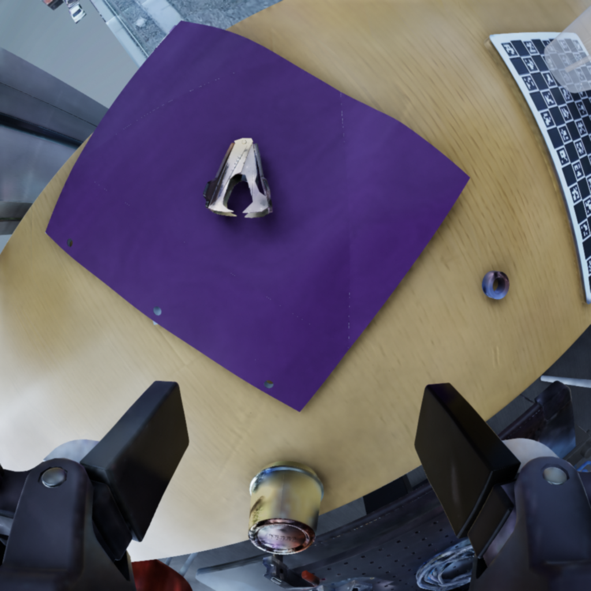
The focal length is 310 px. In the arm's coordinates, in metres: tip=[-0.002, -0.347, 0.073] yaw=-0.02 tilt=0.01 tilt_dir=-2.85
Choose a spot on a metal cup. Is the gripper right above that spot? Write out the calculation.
Metal cup: pixel (286, 528)
Spot straight below the gripper: (299, 302)
Error right in the picture ~ -0.010 m
Error up in the picture ~ -0.177 m
Picture right, in the arm's axes = (cos(yaw), sin(yaw)) = (cos(-0.02), sin(-0.02)) = (1.000, -0.020)
Picture up, in the arm's axes = (-sin(yaw), cos(yaw)) = (0.020, 1.000)
Move = error right * picture right + error up * picture up = -0.010 * (1.000, -0.020) + (-0.177) * (0.020, 1.000) = (-0.014, -0.177) m
Goal = tip + move = (-0.002, -0.347) + (-0.014, -0.177) = (-0.016, -0.524) m
Distance to move = sqrt((-0.014)**2 + (-0.177)**2) = 0.178 m
Lined up (within 0.02 m)? 0.178 >= 0.02, so no
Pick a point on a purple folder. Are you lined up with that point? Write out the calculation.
Purple folder: pixel (323, 176)
Spot straight below the gripper: (299, 302)
Error right in the picture ~ 0.016 m
Error up in the picture ~ 0.092 m
Picture right, in the arm's axes = (cos(yaw), sin(yaw)) = (cos(-0.02), sin(-0.02)) = (1.000, -0.020)
Picture up, in the arm's axes = (-sin(yaw), cos(yaw)) = (0.020, 1.000)
Move = error right * picture right + error up * picture up = 0.016 * (1.000, -0.020) + 0.092 * (0.020, 1.000) = (0.018, 0.092) m
Goal = tip + move = (-0.002, -0.347) + (0.018, 0.092) = (0.016, -0.255) m
Distance to move = sqrt(0.018**2 + 0.092**2) = 0.094 m
Lined up (within 0.02 m)? 0.094 >= 0.02, so no
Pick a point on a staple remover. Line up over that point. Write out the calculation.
Staple remover: pixel (214, 191)
Spot straight below the gripper: (299, 302)
Error right in the picture ~ -0.057 m
Error up in the picture ~ 0.078 m
Picture right, in the arm's axes = (cos(yaw), sin(yaw)) = (cos(-0.02), sin(-0.02)) = (1.000, -0.020)
Picture up, in the arm's axes = (-sin(yaw), cos(yaw)) = (0.020, 1.000)
Move = error right * picture right + error up * picture up = -0.057 * (1.000, -0.020) + 0.078 * (0.020, 1.000) = (-0.055, 0.079) m
Goal = tip + move = (-0.002, -0.347) + (-0.055, 0.079) = (-0.057, -0.268) m
Distance to move = sqrt((-0.055)**2 + 0.079**2) = 0.096 m
Lined up already (within 0.02 m)? 0.096 >= 0.02, so no
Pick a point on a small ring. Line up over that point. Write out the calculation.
Small ring: pixel (490, 280)
Spot straight below the gripper: (299, 302)
Error right in the picture ~ 0.160 m
Error up in the picture ~ 0.018 m
Picture right, in the arm's axes = (cos(yaw), sin(yaw)) = (cos(-0.02), sin(-0.02)) = (1.000, -0.020)
Picture up, in the arm's axes = (-sin(yaw), cos(yaw)) = (0.020, 1.000)
Move = error right * picture right + error up * picture up = 0.160 * (1.000, -0.020) + 0.018 * (0.020, 1.000) = (0.160, 0.015) m
Goal = tip + move = (-0.002, -0.347) + (0.160, 0.015) = (0.158, -0.332) m
Distance to move = sqrt(0.160**2 + 0.015**2) = 0.161 m
Lined up already (within 0.02 m)? 0.161 >= 0.02, so no
